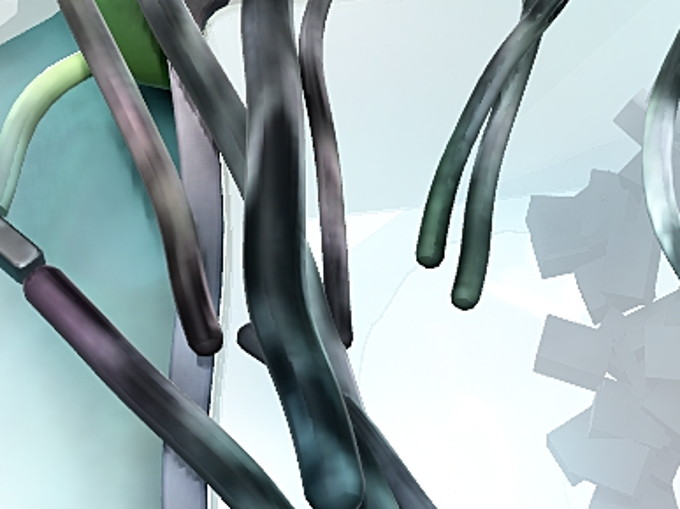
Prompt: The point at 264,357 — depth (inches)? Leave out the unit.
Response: 12.9

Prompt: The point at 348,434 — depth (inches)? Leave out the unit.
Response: 12.5

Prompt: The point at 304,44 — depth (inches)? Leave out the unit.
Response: 13.9

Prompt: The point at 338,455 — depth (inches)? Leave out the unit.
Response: 12.4

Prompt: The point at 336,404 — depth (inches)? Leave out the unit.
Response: 12.6

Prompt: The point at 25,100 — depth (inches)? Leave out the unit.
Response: 15.3

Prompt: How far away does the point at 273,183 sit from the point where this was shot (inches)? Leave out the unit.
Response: 13.2

